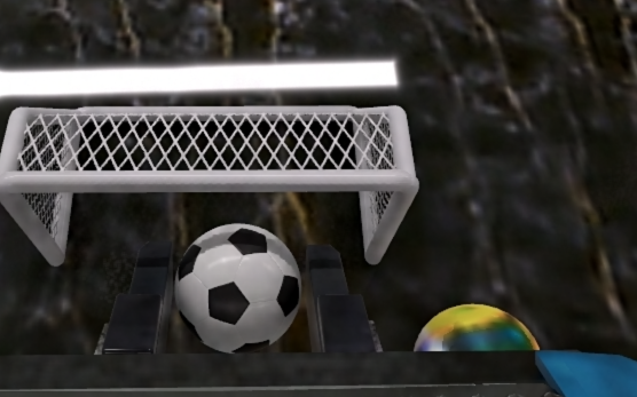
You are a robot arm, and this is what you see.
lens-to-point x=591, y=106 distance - 280mm
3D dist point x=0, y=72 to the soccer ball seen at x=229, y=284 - 150mm
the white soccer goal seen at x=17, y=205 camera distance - 182mm
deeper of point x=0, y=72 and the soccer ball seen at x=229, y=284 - point x=0, y=72
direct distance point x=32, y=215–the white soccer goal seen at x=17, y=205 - 12mm
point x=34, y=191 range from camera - 172mm
